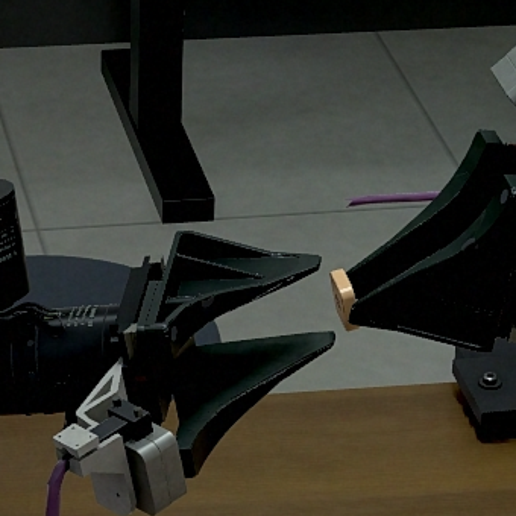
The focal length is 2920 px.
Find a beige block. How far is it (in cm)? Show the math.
Pixel: (340, 296)
Edges: (338, 270), (351, 330)
Apparent size = sqrt((351 - 338)**2 + (330 - 270)**2) = 61 px
Physical size ~ 3.4 cm
Distance = focal length * physical size / apparent size = 2920 * 3.4 / 61 = 162.8 cm
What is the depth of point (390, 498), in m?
1.905
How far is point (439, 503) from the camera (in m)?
1.904
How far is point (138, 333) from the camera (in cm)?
152.2
